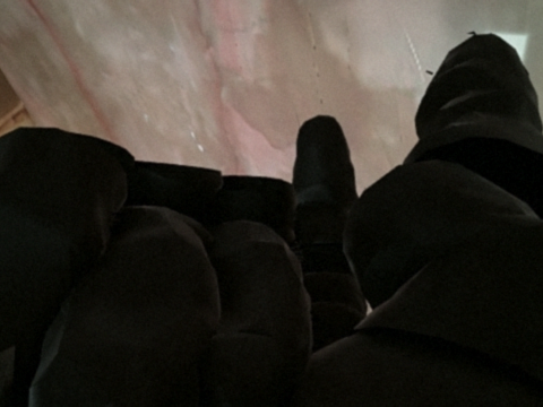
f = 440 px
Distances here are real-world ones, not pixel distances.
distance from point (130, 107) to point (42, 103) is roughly 178 mm
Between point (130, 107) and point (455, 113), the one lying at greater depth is point (130, 107).
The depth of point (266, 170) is 256 mm.
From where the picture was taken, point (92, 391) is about 32 mm away.
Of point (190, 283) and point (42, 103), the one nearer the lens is point (190, 283).
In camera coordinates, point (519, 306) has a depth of 45 mm.
